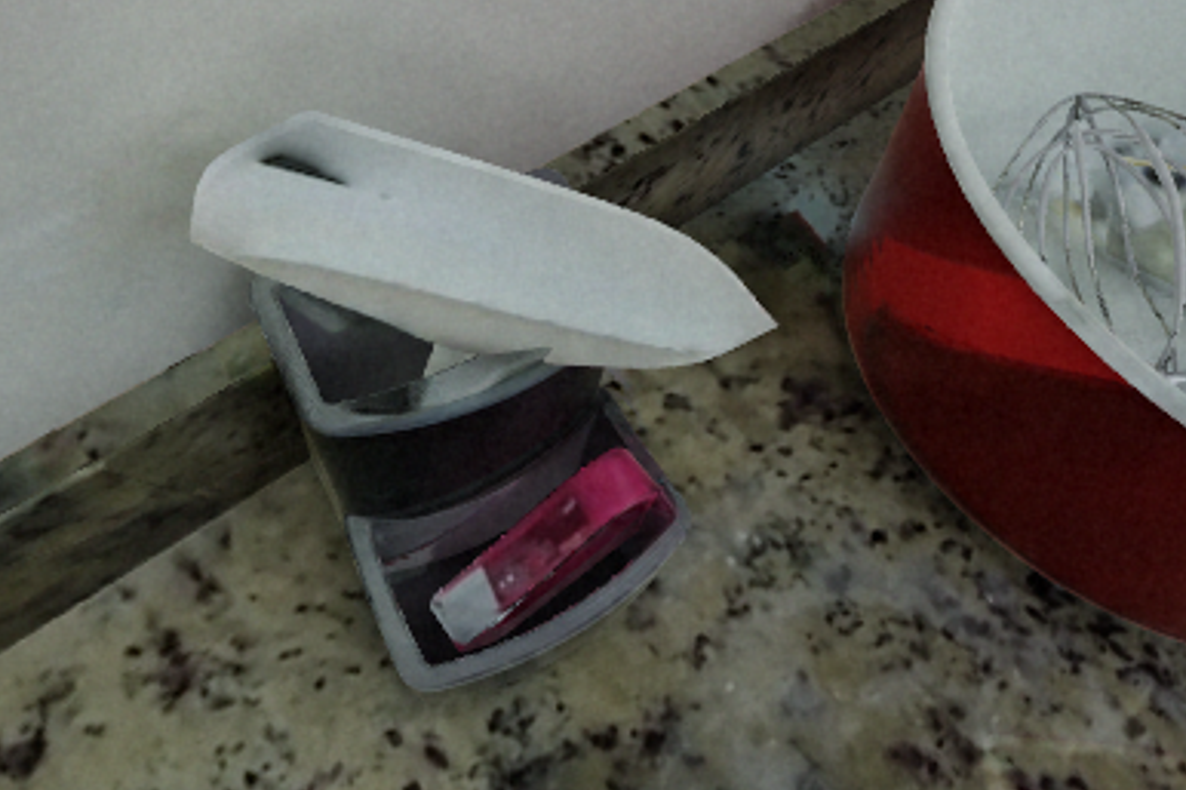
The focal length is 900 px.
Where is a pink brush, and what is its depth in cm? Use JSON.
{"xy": [539, 548], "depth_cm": 27.3}
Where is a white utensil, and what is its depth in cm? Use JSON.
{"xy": [262, 210], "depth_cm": 17.2}
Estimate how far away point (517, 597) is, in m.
0.27
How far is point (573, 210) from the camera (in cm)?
19.7
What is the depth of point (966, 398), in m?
0.32
